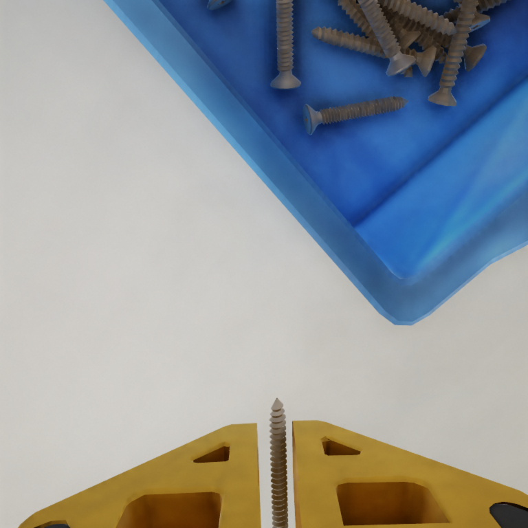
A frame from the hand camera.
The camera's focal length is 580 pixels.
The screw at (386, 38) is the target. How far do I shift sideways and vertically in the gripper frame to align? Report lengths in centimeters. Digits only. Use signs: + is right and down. [2.6, -5.1]
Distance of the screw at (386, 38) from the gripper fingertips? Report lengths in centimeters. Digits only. 8.7
